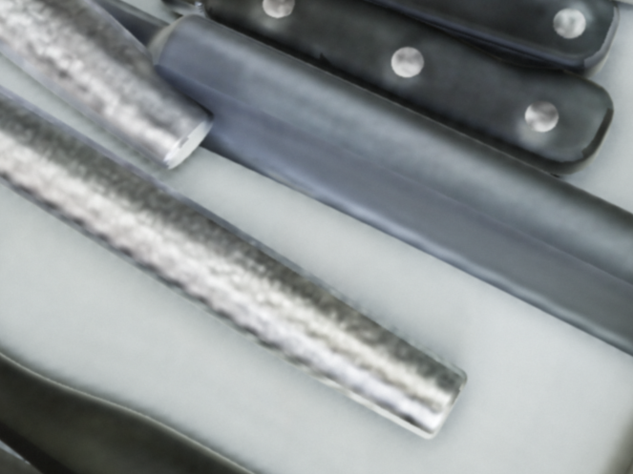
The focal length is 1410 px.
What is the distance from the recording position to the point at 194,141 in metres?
0.32

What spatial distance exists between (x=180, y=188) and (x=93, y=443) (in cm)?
7.1

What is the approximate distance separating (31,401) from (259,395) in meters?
0.05

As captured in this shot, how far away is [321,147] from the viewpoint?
0.31m

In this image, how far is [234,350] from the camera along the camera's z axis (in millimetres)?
327

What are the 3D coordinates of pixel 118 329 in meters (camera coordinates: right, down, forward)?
(-0.046, 0.022, 0.333)

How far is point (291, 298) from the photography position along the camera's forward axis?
0.995ft

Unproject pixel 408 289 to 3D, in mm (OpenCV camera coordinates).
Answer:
(21, 12, 326)

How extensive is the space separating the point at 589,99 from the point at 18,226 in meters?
0.14

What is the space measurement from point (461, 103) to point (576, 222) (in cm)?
4.6

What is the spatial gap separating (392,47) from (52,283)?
98 millimetres

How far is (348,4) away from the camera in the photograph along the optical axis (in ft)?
1.08

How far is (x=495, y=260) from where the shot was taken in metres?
0.31

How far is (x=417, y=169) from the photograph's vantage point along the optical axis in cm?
29.7

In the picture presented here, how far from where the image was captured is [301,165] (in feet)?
1.05

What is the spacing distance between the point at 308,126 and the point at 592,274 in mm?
68

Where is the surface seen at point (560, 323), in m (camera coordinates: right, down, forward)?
(0.055, 0.020, 0.319)

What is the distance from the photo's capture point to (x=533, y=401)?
315 millimetres
